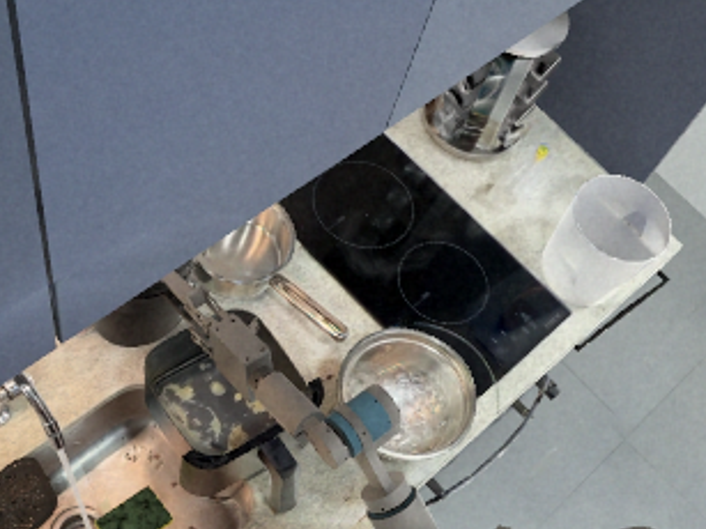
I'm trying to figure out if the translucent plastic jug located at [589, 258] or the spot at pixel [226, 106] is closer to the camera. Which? the spot at pixel [226, 106]
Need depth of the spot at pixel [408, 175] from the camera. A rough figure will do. 1.8 metres
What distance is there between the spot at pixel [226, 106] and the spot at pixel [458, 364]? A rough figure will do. 0.8 metres
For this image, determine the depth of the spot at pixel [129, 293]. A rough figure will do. 0.9 metres
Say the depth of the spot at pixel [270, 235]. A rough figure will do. 1.6 metres
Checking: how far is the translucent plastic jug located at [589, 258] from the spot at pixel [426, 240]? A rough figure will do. 0.3 metres
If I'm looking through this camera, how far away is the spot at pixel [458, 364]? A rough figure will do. 1.5 metres
